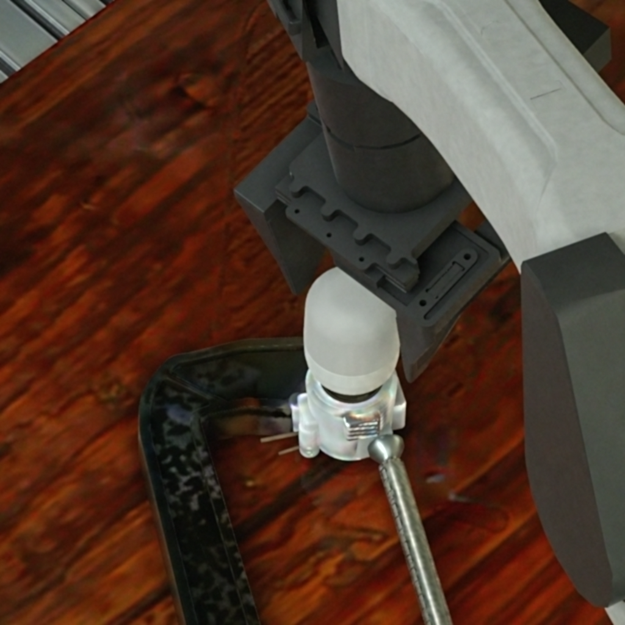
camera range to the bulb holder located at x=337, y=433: 107.3 centimeters.
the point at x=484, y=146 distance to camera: 70.7 centimeters.
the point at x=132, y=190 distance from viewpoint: 121.4 centimeters.
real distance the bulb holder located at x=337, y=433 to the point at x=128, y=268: 18.1 centimeters.
